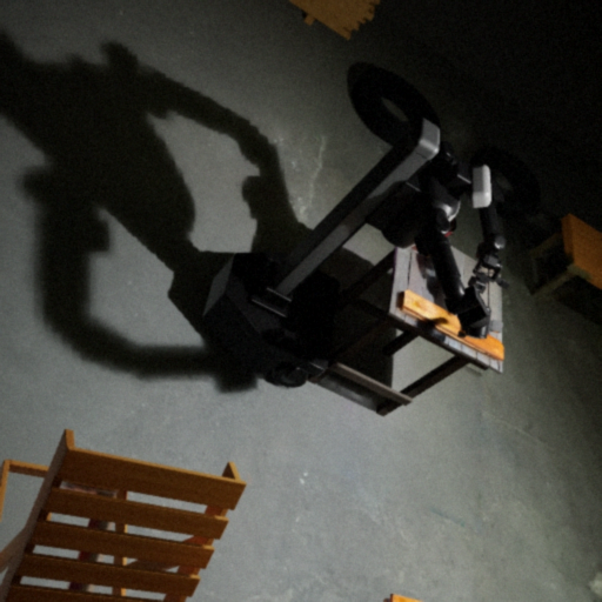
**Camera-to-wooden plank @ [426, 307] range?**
roughly 3.37 meters

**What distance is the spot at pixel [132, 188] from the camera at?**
roughly 3.94 meters

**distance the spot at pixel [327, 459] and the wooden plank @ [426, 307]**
roughly 0.94 meters

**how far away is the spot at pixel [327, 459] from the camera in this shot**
roughly 3.75 meters

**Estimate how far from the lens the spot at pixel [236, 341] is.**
roughly 3.66 meters

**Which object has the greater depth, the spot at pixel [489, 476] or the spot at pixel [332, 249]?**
the spot at pixel [489, 476]

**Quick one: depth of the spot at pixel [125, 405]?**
roughly 3.32 meters

